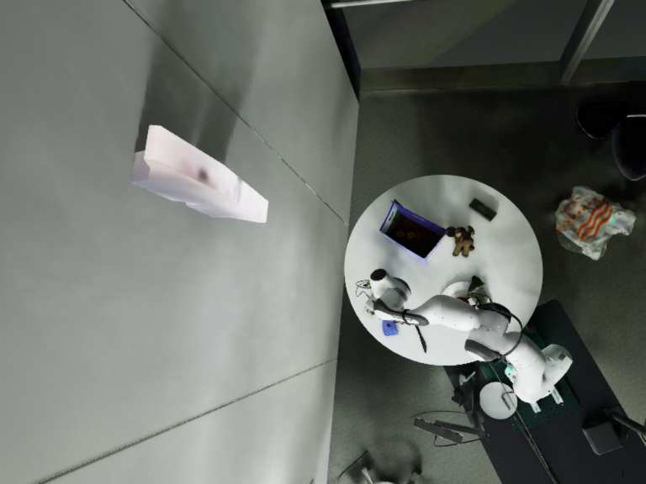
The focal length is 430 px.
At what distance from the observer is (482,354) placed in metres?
1.492

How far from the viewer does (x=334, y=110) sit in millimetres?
2708

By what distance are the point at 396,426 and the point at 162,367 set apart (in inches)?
89.94

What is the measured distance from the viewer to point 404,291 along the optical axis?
176.7cm

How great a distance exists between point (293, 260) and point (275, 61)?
89.2cm

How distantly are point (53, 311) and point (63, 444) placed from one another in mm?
269

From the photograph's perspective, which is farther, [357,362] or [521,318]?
[357,362]

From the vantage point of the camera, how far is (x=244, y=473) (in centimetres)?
167.2

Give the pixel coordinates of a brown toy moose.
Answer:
(464, 236)

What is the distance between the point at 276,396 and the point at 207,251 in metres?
0.947

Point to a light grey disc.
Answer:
[493,390]

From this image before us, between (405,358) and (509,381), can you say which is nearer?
(509,381)

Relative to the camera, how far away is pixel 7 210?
706 millimetres

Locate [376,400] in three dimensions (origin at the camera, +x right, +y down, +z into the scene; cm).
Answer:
(37.8, 112.2, 305.2)

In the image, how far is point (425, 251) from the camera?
6.824 ft

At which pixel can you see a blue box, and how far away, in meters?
[411, 230], 2.112 meters

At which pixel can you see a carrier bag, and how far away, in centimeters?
[579, 226], 279.7 centimeters

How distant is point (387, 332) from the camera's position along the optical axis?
6.718 feet

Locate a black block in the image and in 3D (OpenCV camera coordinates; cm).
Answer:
(483, 210), at (75.0, -14.8, 201.9)

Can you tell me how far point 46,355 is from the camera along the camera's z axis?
31.19 inches

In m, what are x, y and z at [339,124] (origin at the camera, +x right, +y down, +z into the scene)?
(0.109, -0.777, 2.854)

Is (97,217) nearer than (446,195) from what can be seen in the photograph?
Yes
